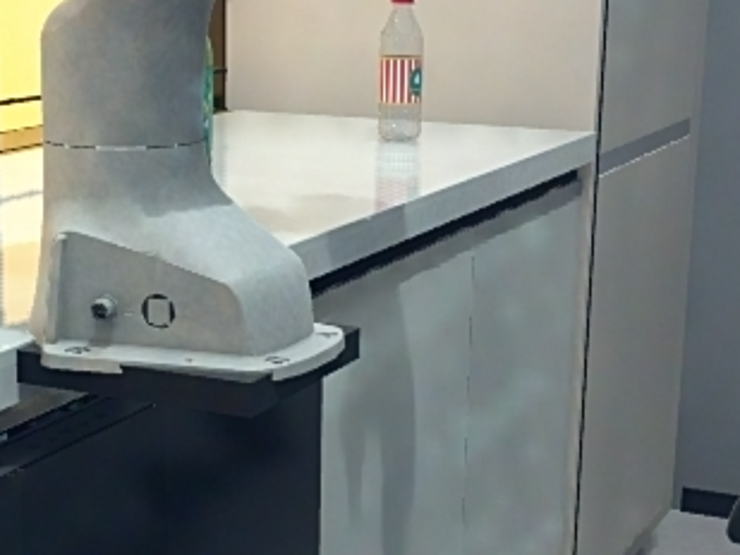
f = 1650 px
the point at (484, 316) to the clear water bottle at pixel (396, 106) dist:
34 cm.
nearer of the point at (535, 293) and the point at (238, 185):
The point at (238, 185).
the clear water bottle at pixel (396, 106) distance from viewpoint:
220 cm.
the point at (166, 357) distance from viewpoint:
107 cm.
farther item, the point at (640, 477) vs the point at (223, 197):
The point at (640, 477).
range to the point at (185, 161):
110 cm.
